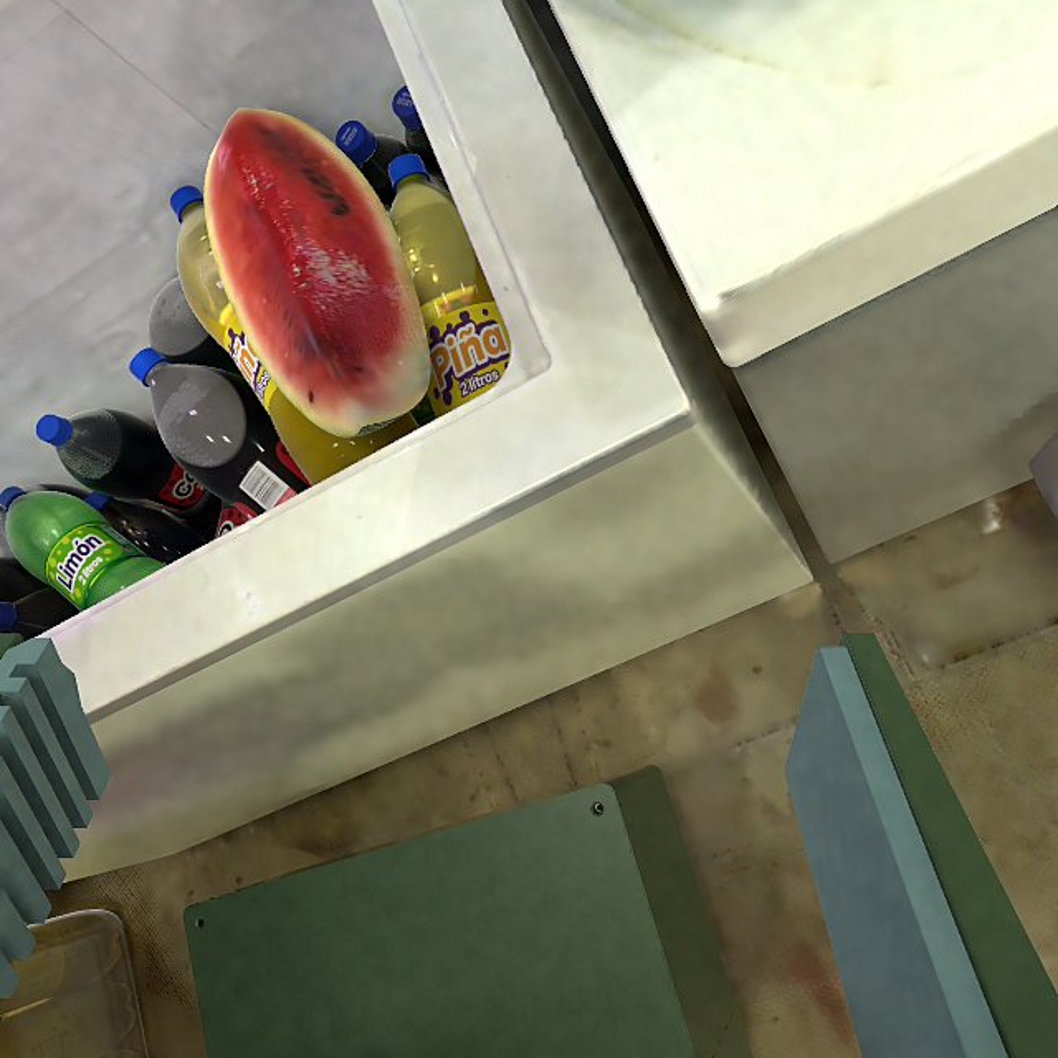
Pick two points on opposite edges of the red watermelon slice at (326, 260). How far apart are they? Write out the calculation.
Physical size ~ 13.8 cm
Endpoints: (230, 302), (396, 231)
Size in the image = sqrt((396 - 230)**2 + (302 - 231)**2) = 181 px
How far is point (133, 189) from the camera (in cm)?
76.9
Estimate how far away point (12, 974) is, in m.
0.093
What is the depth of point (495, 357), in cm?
67.7
